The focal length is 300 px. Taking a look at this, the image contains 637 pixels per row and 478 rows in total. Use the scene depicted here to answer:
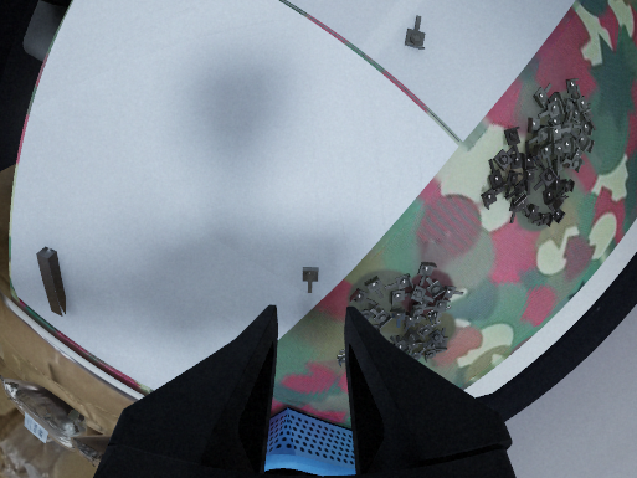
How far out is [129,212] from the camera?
0.440 ft

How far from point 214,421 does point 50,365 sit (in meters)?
0.310

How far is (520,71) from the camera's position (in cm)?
10.5

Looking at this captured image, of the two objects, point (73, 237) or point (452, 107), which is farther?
point (73, 237)

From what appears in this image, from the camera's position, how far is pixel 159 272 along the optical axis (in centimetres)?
15.0

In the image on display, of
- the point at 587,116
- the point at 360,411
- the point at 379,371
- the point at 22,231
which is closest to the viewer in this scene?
the point at 379,371

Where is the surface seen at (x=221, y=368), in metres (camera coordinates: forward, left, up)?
(0.062, 0.022, -0.030)

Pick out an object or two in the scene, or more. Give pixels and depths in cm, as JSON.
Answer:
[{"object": "large cardboard box", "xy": [37, 353], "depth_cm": 18.9}, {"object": "metal bar", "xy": [51, 286], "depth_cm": 14.4}, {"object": "white work board", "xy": [160, 77], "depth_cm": 10.6}]

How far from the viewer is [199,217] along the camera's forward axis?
0.137m

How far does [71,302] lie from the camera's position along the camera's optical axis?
0.533 ft

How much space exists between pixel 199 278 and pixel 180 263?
0.51 inches

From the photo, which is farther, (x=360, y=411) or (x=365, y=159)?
(x=365, y=159)

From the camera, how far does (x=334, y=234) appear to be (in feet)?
0.465

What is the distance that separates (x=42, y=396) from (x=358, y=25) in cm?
42.4

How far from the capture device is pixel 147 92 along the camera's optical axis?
10.8 cm

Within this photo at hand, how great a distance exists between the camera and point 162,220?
0.137m

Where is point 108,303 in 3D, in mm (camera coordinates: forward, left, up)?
(162, 138, -43)

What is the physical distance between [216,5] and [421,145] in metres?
0.108
